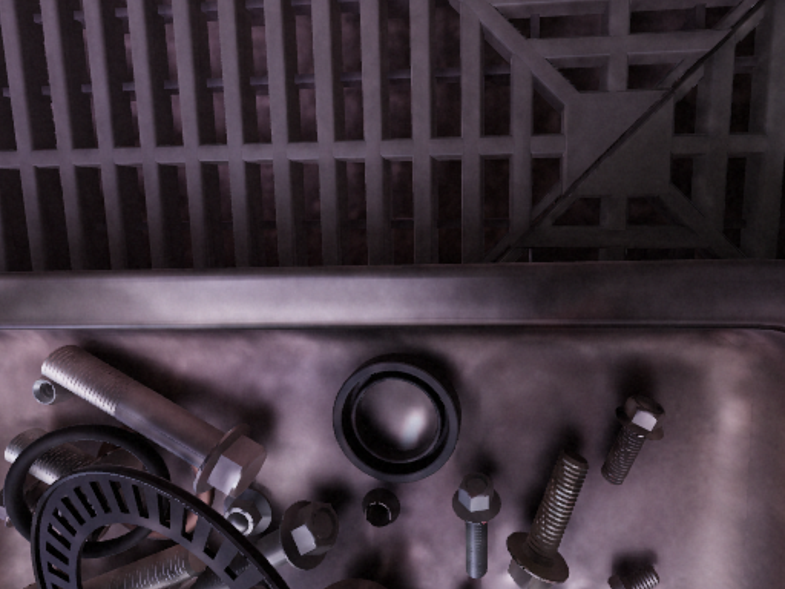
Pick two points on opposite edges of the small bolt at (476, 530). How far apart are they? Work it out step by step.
True span ~ 3.0 cm
Opposite edges: (476, 472), (476, 578)
Span in pixels = 578 - 472 = 106 px
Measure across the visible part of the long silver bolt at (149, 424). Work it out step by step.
True span ~ 6.2 cm
Opposite edges: (53, 381), (257, 474)
Span in pixels = sqrt((257 - 53)**2 + (474 - 381)**2) = 224 px
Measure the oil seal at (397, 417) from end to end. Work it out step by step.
True span ~ 3.5 cm
Opposite edges: (397, 352), (397, 483)
Span in pixels = 483 - 352 = 131 px
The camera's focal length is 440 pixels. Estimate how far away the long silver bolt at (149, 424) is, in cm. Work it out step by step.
Distance from the camera = focal length * true span / span in pixels = 440 * 6.2 / 224 = 12.2 cm
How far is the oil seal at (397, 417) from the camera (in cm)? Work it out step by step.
Distance from the camera = focal length * true span / span in pixels = 440 * 3.5 / 131 = 11.8 cm
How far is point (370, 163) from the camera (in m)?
0.12
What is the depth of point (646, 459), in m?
0.12
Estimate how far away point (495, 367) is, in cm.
11.8
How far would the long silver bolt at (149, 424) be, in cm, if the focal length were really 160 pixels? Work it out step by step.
Distance from the camera = focal length * true span / span in pixels = 160 * 6.2 / 224 = 4.4 cm
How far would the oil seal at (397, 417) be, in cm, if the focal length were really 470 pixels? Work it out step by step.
Distance from the camera = focal length * true span / span in pixels = 470 * 3.5 / 131 = 12.6 cm
